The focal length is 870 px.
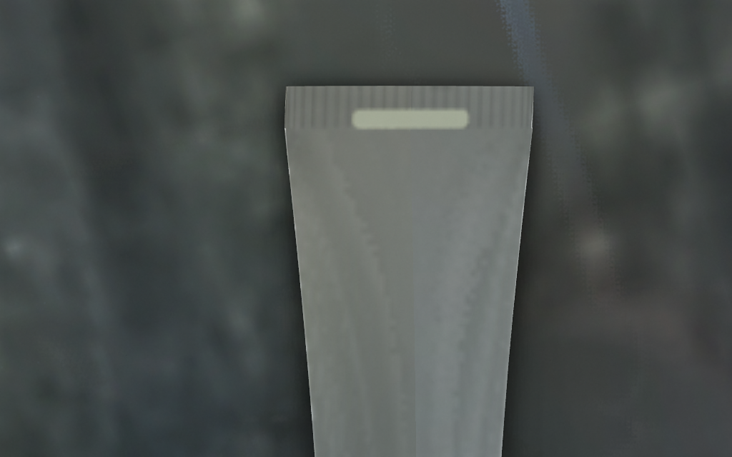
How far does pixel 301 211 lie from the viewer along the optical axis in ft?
0.592

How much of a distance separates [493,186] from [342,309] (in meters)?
0.041

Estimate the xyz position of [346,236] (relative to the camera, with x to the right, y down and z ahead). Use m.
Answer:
(-0.004, 0.002, 0.178)

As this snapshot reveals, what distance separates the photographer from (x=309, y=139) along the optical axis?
0.181 metres

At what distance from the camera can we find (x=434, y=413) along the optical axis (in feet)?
0.568

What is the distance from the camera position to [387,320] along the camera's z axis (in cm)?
17.5

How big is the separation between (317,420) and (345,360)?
0.015 metres

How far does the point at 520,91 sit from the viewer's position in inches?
7.28

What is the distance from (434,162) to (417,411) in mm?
51

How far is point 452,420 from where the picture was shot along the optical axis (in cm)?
17.4

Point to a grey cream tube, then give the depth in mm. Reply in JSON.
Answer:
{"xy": [384, 218], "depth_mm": 179}

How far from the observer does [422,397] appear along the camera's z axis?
17.3cm

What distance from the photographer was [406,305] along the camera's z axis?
0.576 ft

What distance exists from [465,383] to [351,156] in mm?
52

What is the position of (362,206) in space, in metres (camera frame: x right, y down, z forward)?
(-0.001, -0.005, 0.179)
